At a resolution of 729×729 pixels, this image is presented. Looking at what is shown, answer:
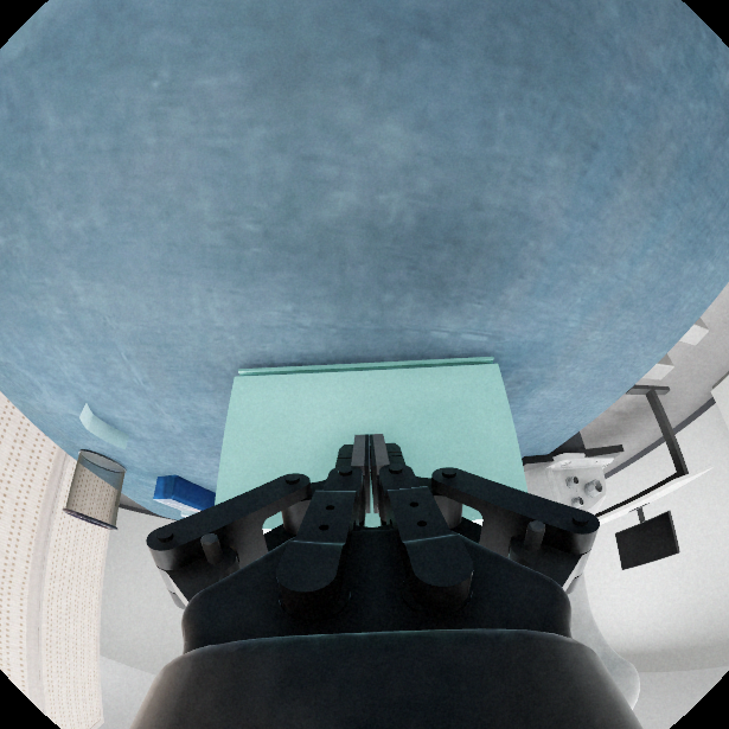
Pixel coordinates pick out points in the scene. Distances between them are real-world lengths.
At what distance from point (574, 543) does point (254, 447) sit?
0.15 metres

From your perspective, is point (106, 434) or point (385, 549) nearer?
point (385, 549)

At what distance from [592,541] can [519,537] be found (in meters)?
0.02

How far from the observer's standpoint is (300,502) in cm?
10.2

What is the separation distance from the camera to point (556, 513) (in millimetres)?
75

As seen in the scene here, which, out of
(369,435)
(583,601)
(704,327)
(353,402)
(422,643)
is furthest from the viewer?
(583,601)

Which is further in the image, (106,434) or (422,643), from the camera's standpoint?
(106,434)

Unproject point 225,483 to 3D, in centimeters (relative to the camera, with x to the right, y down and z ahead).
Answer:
(-7.4, 6.3, 15.7)

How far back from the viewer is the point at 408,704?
0.053 ft

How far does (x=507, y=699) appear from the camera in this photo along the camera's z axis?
0.02 meters

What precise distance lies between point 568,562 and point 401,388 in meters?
0.13

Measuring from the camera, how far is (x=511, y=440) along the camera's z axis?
0.540 ft

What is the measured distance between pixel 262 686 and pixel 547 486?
17.00 inches

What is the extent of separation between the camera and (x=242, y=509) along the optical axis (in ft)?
0.29

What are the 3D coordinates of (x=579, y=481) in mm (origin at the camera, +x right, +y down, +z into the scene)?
(297, 164, 370)

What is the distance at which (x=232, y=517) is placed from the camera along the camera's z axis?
0.08m

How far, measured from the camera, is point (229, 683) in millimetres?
19
